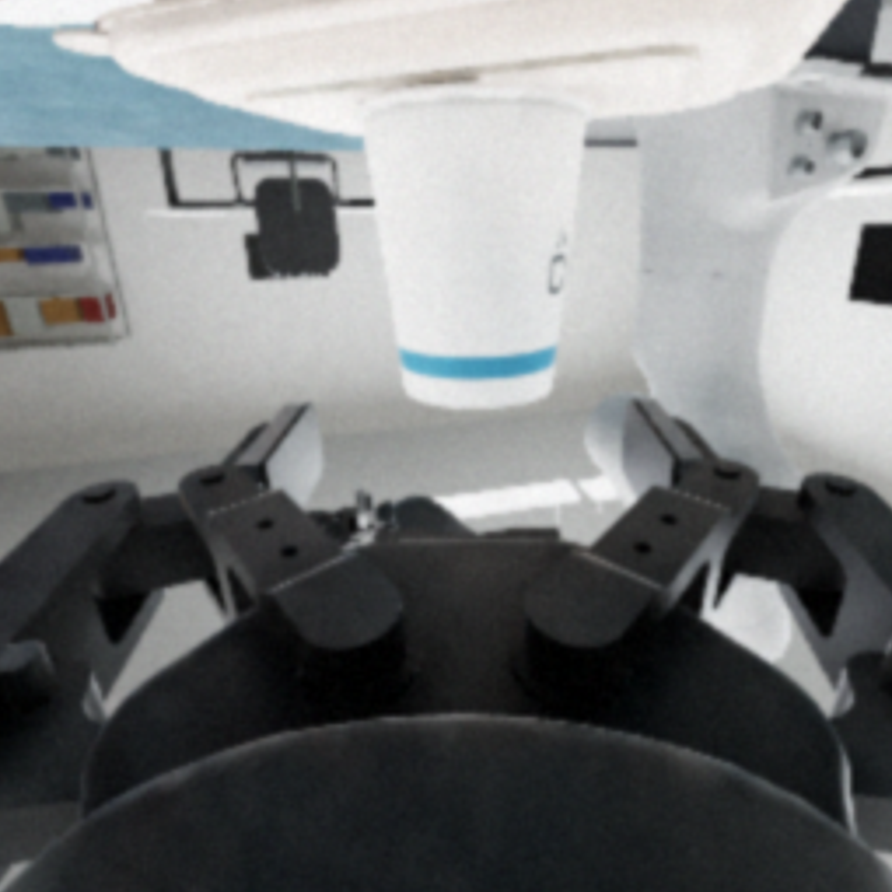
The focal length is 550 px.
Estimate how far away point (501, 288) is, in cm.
15.2
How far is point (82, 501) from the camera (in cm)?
9.9
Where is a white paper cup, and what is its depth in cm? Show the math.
Position in the image: (487, 337)
Endpoints: (473, 80), (473, 408)
Span in the image = 408 − 80 = 328 px
Real span ≈ 8.5 cm
Depth = focal length × real span ÷ span in the image = 550 × 8.5 ÷ 328 = 14.3 cm
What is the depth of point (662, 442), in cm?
12.1
